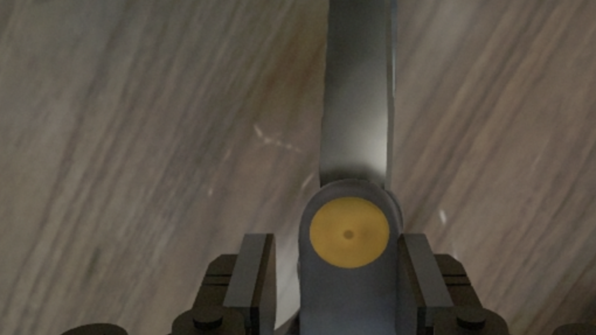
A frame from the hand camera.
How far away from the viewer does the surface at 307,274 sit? 0.152 meters
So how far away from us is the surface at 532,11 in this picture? 0.230 meters
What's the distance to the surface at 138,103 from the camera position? 0.241 meters
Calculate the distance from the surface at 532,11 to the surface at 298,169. 0.100 meters
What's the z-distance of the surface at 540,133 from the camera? 0.244 meters
